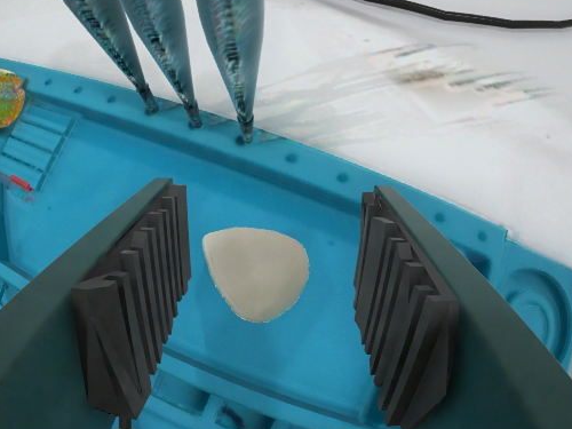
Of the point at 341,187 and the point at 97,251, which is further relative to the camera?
the point at 341,187

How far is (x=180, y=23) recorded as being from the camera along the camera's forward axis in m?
0.060

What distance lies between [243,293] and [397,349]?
57 mm

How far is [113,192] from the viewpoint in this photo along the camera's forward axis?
0.105 meters

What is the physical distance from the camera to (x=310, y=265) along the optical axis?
0.335 feet

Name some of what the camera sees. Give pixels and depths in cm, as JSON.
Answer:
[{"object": "off-white pry pick", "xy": [261, 286], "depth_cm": 9.8}]

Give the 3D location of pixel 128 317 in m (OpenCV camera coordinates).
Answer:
(-0.020, 0.013, 0.043)

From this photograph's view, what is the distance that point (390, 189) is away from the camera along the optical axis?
76mm

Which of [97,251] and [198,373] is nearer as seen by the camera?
[97,251]

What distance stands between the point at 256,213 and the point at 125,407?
6.9 centimetres

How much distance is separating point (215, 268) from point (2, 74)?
3.97 inches

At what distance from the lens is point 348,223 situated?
0.106 metres

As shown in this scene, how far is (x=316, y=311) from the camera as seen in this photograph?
0.099 metres

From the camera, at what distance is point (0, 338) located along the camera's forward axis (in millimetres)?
26

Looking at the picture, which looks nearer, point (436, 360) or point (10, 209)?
point (436, 360)

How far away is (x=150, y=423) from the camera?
0.290 ft

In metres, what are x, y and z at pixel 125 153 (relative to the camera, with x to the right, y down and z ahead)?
(-0.051, -0.019, 0.108)

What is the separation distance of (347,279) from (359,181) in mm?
27
